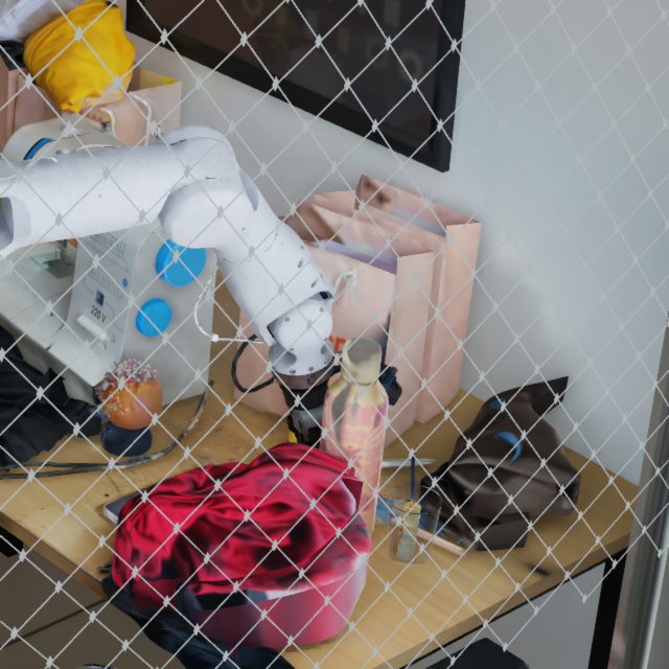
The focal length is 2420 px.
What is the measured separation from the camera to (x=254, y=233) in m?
2.75

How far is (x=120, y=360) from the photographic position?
124.88 inches

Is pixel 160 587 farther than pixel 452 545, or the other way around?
pixel 452 545

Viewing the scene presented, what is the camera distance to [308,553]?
277.3cm

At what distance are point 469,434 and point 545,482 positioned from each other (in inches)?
5.89

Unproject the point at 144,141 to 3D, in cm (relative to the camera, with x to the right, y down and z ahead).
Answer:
(-28.2, -28.7, 360.4)

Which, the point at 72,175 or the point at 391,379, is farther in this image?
the point at 391,379

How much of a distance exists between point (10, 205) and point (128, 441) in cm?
60.4

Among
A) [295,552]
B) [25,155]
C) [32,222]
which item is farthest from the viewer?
[25,155]

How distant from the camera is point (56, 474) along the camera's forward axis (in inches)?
121.64

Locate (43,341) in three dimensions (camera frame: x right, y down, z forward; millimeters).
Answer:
(-391, 9, 3256)

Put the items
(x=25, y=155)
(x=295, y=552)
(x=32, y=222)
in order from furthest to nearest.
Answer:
(x=25, y=155), (x=295, y=552), (x=32, y=222)

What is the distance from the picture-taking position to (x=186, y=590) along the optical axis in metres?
2.77

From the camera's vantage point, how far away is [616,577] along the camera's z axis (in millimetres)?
3178

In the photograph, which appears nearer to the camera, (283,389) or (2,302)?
(283,389)

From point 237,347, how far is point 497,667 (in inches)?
25.59

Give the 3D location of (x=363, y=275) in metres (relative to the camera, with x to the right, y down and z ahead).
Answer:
(0.037, -0.076, 3.124)

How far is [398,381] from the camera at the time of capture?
320.9 cm

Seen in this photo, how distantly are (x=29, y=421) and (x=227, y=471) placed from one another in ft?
1.18

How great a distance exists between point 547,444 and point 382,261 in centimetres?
33.1

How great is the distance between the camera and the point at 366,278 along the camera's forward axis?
10.245 ft

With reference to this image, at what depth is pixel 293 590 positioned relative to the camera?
9.014ft

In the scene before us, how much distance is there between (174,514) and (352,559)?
0.22m
